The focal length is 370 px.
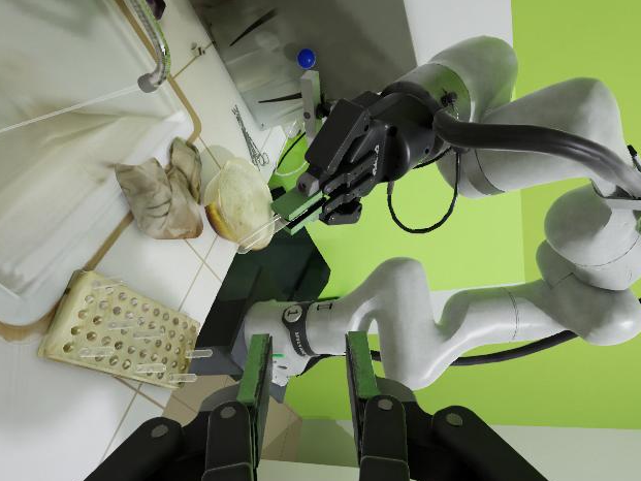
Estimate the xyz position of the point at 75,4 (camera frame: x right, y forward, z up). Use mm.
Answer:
(-389, 615, 373)

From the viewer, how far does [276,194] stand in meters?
1.13

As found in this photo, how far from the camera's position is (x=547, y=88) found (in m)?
0.38

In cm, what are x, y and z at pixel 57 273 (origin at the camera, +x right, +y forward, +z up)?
(-33.3, 46.8, -4.2)

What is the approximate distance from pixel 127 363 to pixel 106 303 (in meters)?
0.09

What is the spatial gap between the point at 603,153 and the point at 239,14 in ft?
2.58

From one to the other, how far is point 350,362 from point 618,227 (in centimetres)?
50.2

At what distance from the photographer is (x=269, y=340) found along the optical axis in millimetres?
147

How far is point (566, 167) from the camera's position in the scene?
36.8 centimetres

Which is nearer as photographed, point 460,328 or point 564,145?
point 564,145

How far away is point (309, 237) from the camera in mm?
1228

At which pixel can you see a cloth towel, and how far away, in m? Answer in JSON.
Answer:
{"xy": [173, 201], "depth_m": 0.634}

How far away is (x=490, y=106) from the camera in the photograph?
1.413ft

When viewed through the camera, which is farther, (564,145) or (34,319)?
(34,319)

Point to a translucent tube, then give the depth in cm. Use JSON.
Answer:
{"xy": [245, 245], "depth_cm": 28.9}

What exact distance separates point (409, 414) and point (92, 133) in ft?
2.62

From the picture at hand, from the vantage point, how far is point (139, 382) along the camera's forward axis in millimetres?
541

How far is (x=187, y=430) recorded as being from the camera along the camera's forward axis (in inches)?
4.29

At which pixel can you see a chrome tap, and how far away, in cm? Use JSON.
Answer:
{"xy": [147, 81], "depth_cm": 43.3}

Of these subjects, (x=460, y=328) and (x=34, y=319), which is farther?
(x=460, y=328)
